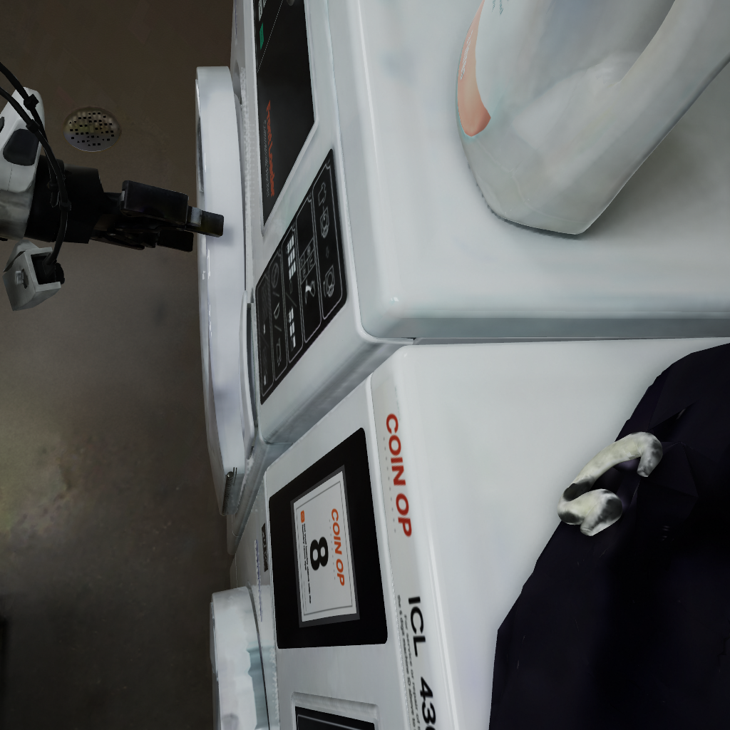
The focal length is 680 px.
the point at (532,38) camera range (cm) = 30
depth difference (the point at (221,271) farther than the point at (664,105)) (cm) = 44
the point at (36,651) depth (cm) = 122
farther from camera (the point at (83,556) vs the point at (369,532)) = point at (83,556)
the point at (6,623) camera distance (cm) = 123
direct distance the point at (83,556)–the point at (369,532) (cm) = 112
